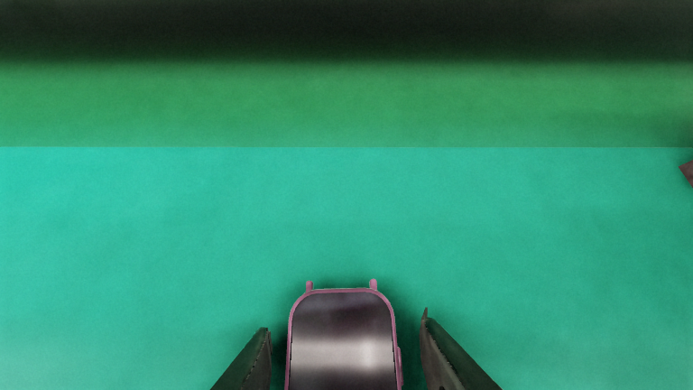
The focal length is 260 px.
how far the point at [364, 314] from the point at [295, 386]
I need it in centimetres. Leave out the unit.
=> 3.0
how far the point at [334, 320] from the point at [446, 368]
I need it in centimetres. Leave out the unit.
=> 3.6
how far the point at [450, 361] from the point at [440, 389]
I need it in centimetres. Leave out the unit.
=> 1.5
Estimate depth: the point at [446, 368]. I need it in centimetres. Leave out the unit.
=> 7.1
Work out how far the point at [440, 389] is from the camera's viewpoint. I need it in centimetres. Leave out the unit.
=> 7.6
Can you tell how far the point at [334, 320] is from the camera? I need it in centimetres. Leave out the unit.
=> 8.8
